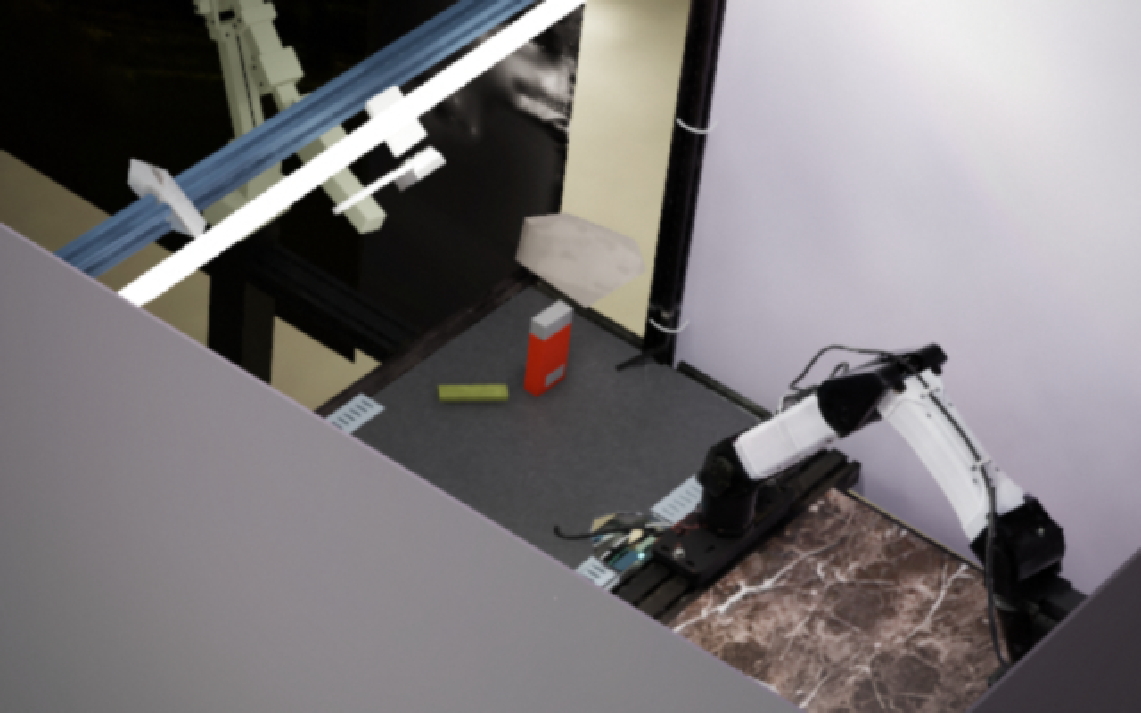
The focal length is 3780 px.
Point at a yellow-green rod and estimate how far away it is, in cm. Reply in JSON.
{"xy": [466, 393], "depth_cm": 452.7}
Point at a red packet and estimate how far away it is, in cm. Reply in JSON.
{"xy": [546, 371], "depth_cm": 453.7}
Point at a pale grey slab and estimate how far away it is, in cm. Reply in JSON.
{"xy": [564, 257], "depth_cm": 467.2}
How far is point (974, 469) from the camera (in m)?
3.96
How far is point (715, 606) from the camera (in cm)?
430.4
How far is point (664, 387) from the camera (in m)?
4.59
